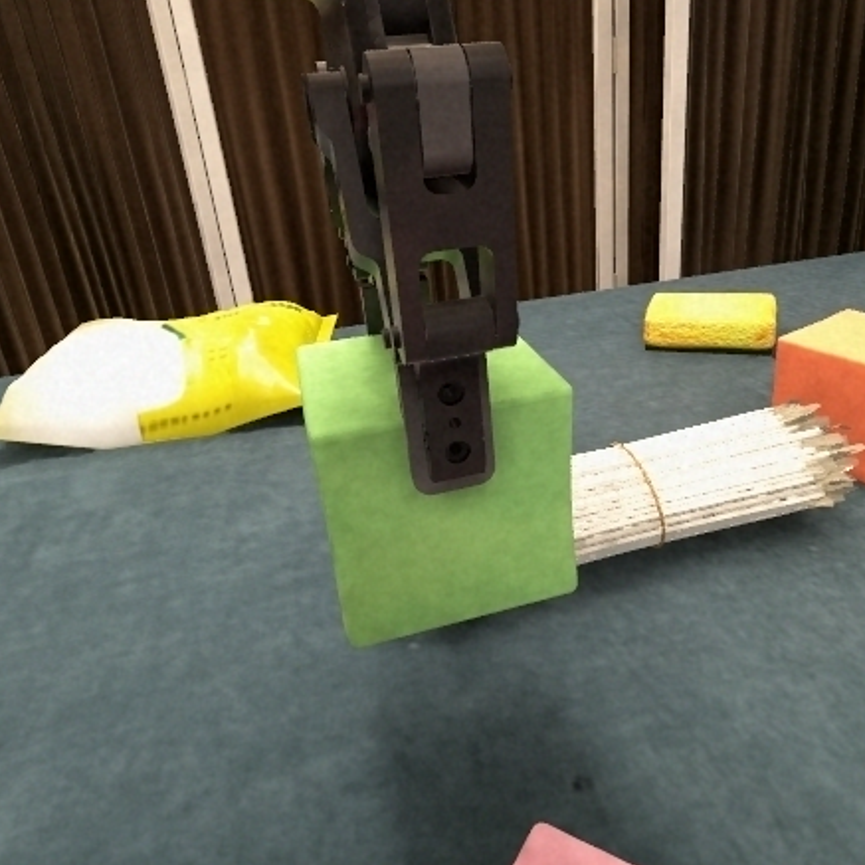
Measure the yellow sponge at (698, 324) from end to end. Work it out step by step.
Real span ~ 9.8 cm
Endpoints: (645, 324), (775, 324)
Apparent span = 775 - 645 = 130 px
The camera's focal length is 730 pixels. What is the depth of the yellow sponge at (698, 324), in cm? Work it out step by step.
Depth = focal length * real span / apparent span = 730 * 9.8 / 130 = 55.0 cm
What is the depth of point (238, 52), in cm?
88.5
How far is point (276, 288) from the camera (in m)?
1.01
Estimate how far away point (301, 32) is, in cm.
89.0
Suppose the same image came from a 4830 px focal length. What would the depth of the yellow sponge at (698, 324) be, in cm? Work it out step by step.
Depth = focal length * real span / apparent span = 4830 * 9.8 / 130 = 364.1 cm
